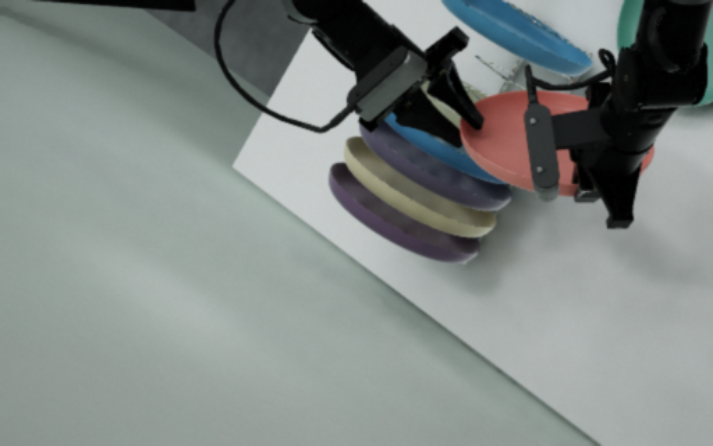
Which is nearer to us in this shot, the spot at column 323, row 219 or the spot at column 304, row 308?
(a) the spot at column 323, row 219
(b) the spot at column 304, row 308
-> (b) the spot at column 304, row 308
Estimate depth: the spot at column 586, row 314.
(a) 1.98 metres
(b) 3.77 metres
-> (a) 1.98 metres
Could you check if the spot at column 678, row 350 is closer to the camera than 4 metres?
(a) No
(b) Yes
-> (b) Yes
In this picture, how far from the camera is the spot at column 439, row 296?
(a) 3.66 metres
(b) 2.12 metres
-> (b) 2.12 metres
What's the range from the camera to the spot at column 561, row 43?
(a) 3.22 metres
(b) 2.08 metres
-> (b) 2.08 metres
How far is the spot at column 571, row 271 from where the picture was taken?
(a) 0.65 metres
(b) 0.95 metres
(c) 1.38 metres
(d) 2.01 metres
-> (d) 2.01 metres
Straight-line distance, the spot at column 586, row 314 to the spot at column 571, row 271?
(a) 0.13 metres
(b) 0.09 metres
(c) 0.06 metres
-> (c) 0.06 metres
